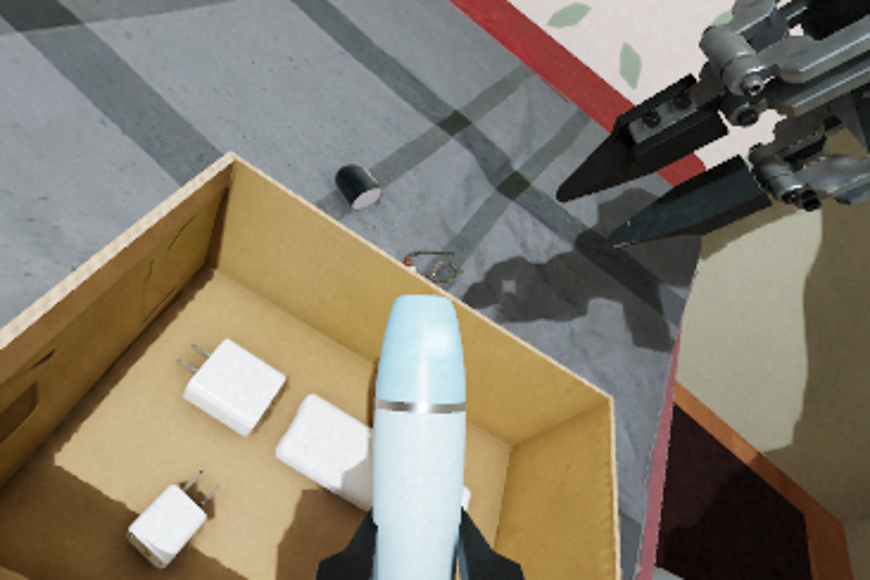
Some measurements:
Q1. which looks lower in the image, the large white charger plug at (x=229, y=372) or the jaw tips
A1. the jaw tips

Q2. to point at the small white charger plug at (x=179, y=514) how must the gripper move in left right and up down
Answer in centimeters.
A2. 12.3 to the left and 7.2 down

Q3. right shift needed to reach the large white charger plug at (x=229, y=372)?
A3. no

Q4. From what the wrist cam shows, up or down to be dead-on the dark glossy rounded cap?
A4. up

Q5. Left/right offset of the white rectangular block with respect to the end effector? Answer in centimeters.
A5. 4.9 to the left

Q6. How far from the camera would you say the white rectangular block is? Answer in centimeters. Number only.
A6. 31.4

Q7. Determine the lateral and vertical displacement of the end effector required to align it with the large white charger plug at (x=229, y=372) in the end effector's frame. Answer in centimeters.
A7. 11.7 to the left and 1.6 down

